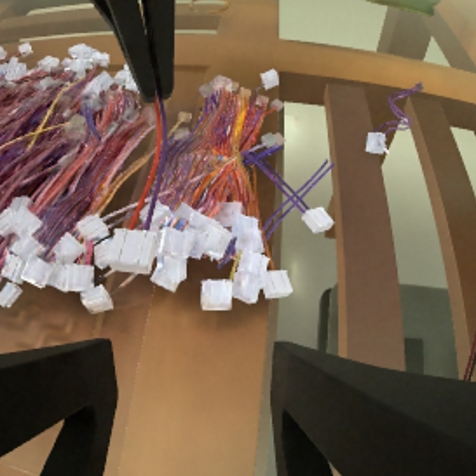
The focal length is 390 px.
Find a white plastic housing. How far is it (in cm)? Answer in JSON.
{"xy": [140, 260], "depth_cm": 8.3}
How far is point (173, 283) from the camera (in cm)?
13.4
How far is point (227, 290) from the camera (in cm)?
13.2
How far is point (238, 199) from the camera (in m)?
0.16
